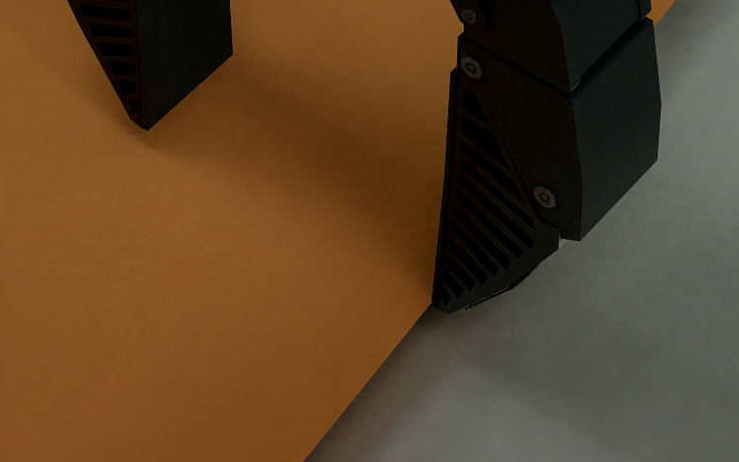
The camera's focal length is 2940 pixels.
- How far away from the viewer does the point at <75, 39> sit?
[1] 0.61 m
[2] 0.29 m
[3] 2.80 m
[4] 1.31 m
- 1
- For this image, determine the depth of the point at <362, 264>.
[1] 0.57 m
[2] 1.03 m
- 1
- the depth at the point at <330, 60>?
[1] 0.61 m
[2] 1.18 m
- 1
